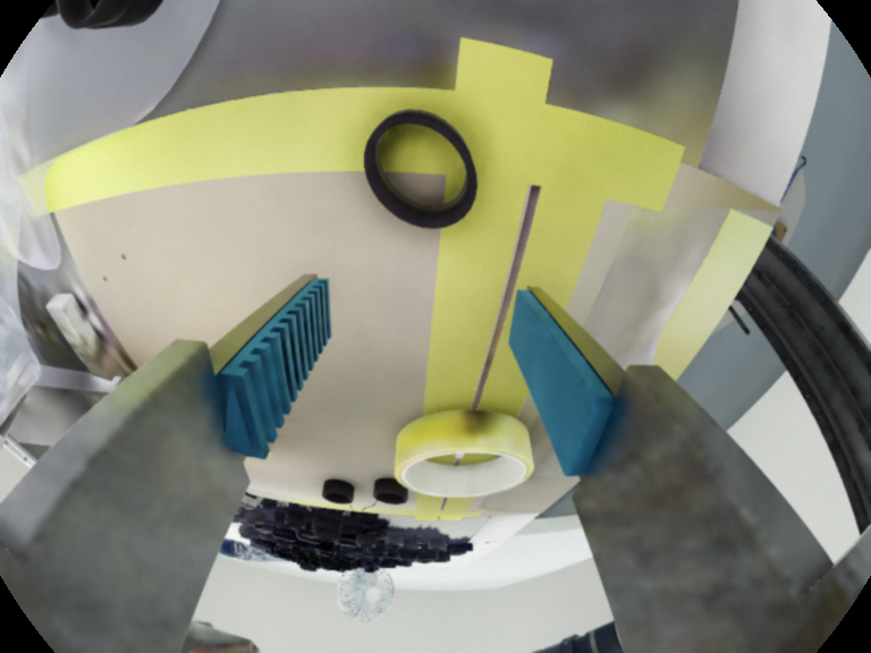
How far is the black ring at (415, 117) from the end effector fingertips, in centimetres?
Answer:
5.1
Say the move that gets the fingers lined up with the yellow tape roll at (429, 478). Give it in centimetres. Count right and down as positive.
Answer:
[0.1, 15.9]
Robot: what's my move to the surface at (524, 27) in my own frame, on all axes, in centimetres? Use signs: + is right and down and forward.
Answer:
[2.8, -8.0, 1.1]
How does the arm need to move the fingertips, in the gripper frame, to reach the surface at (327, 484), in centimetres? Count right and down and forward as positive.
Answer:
[-8.9, 20.3, 10.9]
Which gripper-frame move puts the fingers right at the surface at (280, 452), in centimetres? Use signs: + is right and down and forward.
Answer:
[-11.6, 15.7, 9.9]
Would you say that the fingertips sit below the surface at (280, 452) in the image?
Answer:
no
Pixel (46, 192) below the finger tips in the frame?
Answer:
no
